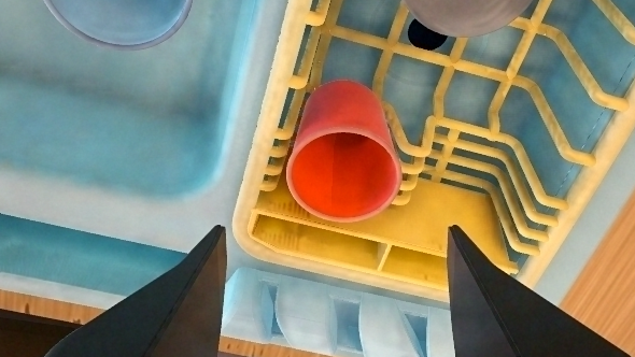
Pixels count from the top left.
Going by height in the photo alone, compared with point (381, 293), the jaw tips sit higher.
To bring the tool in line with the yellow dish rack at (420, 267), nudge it right.
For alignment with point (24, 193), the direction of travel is left.
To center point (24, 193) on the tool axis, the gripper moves 12.6cm left and 1.4cm down.
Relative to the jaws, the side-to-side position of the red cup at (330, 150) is 0.4cm left.
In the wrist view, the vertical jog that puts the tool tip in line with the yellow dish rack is 5.2cm down.
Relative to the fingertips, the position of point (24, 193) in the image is higher.
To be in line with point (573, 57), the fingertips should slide 9.1cm right.
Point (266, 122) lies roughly 7.7cm from the fingertips.
